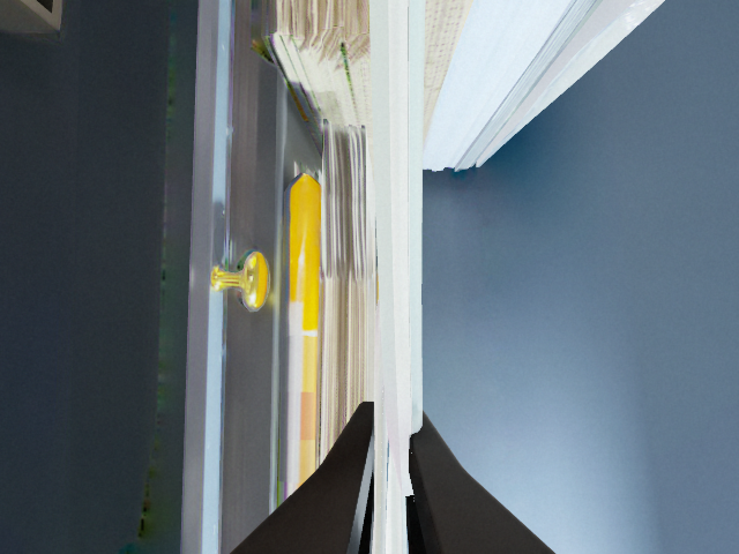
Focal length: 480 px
pixel <356, 166> camera range: 9 inches
camera-to-pixel <298, 466> distance: 9 inches
depth to pixel <409, 447>: 4 inches
3D dist pixel <298, 466> to pixel <452, 528>: 8 inches
pixel <10, 13> → pixel <356, 166> length: 15 inches
